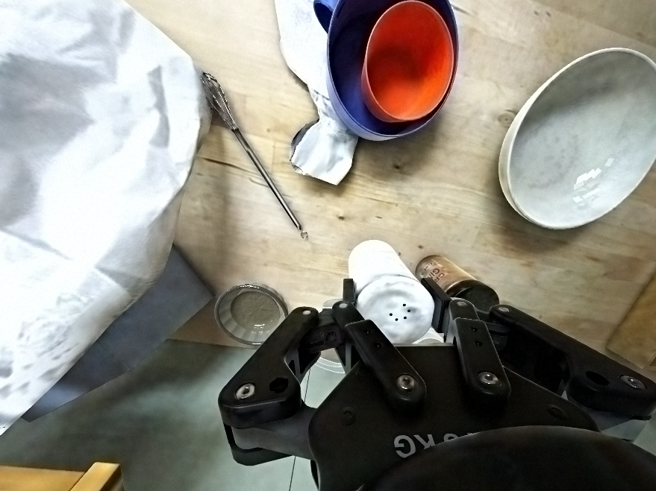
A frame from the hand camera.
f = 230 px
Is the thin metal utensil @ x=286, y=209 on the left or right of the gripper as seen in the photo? Left, no doubt.
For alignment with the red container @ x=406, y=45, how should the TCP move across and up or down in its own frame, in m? It's 0.026 m right and 0.187 m up in the gripper's frame.
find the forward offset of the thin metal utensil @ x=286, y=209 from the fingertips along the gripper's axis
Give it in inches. Still 4.6 in.
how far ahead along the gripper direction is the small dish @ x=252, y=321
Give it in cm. About 11.2 cm.
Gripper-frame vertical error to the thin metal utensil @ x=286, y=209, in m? The up/down offset of the thin metal utensil @ x=286, y=209 from the tool axis, in gripper coordinates, is 0.045 m up.
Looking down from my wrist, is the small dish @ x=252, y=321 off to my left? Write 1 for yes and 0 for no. 1
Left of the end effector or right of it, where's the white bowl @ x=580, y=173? Easy: right.
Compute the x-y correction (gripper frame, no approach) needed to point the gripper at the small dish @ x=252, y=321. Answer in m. In the end effector's frame, pointing the fingers straight at the small dish @ x=252, y=321 calls for a shift of 0.154 m left and 0.099 m down.
